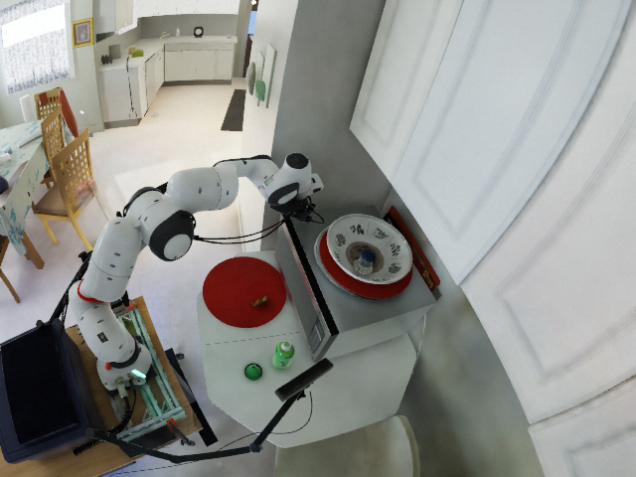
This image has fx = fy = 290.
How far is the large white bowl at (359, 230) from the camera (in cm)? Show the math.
Real span ≈ 32.9 cm
Edges: (329, 229), (410, 270)
Apparent span = √((410 - 329)² + (270 - 229)²) = 91 px
Distance from the camera = focal length · real span / apparent span = 290 · 32.9 / 91 = 104.8 cm
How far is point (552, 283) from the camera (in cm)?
34.6
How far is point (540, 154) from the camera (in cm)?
34.4
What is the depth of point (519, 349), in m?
0.40
